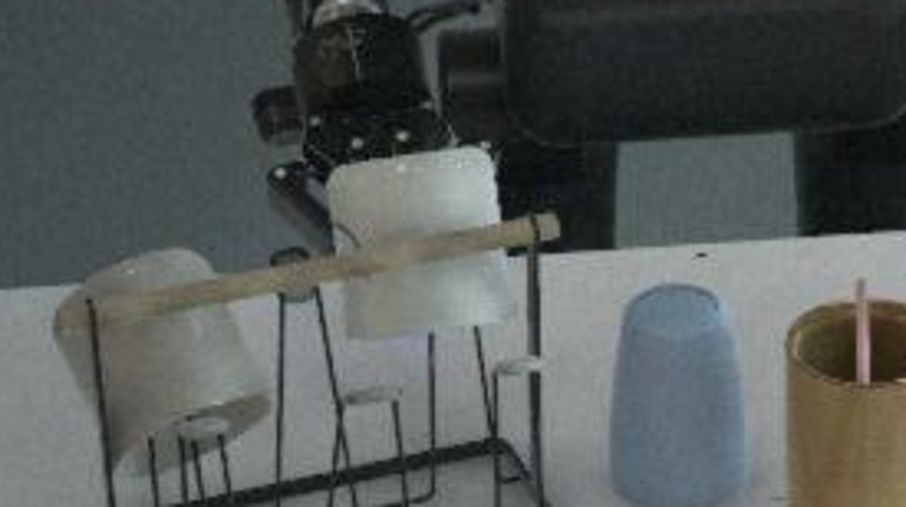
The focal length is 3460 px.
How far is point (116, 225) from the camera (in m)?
3.534
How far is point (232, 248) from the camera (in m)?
3.492
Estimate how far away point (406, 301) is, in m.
1.779
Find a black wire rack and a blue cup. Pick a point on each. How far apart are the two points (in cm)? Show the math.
Black wire rack: at (291, 268), depth ≈ 173.4 cm
Blue cup: at (683, 363), depth ≈ 182.0 cm
Gap in the image plane ≈ 20.4 cm
Depth gap = 182.0 - 173.4 = 8.6 cm
Total distance = sqrt(gap in the image plane^2 + depth gap^2) = sqrt(20.4^2 + 8.6^2) = 22.1 cm
